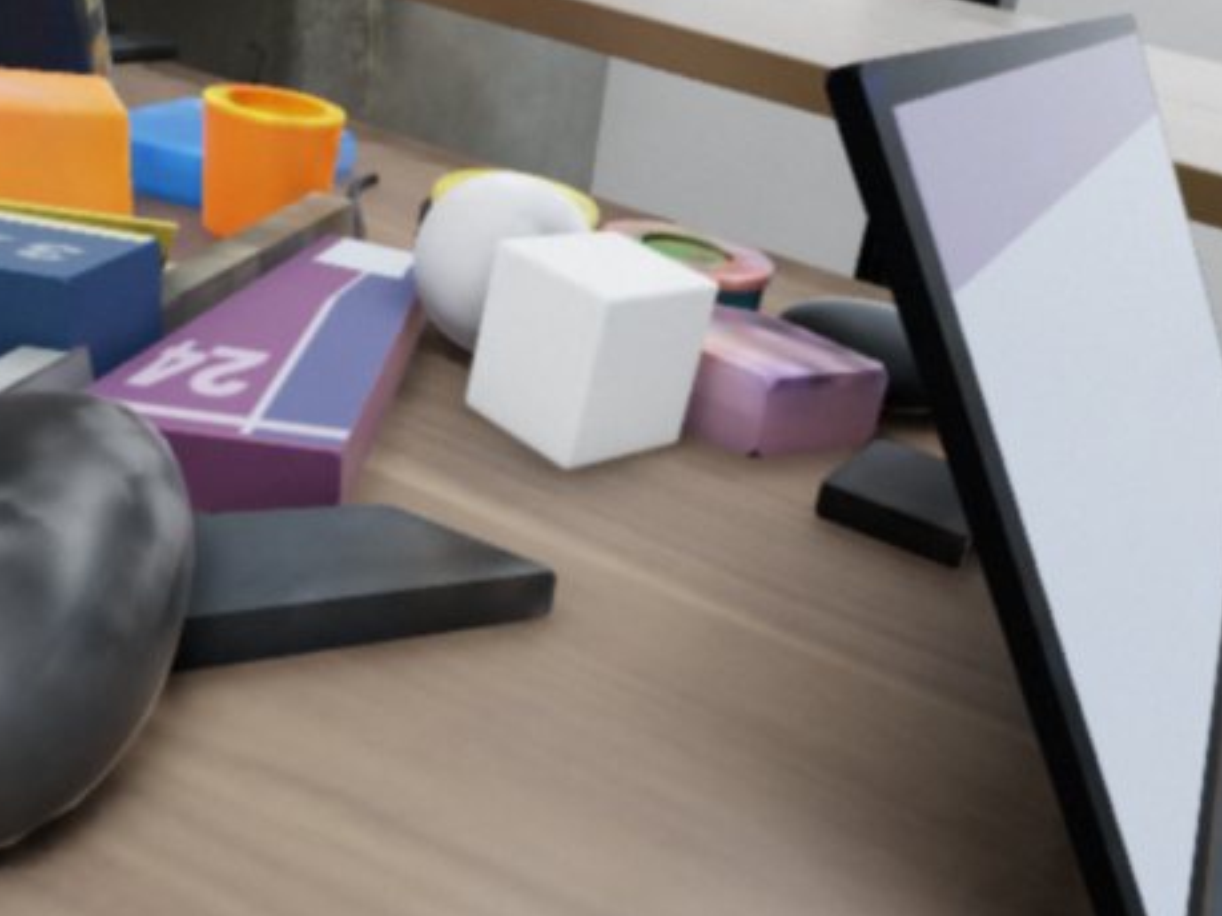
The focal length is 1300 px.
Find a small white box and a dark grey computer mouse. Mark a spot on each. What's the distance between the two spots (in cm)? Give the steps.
Small white box: pixel (587, 323), depth ≈ 38.9 cm
Dark grey computer mouse: pixel (43, 512), depth ≈ 23.8 cm
Difference in the image plane ≈ 9.6 cm
Depth difference = 38.9 - 23.8 = 15.1 cm
Total distance = √(difference in the image plane² + depth difference²) = √(9.6² + 15.1²) = 17.9 cm
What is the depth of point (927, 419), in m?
0.510
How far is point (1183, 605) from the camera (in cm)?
29.5
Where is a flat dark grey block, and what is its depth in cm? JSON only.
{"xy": [238, 571], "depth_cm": 29.5}
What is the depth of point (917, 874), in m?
0.271
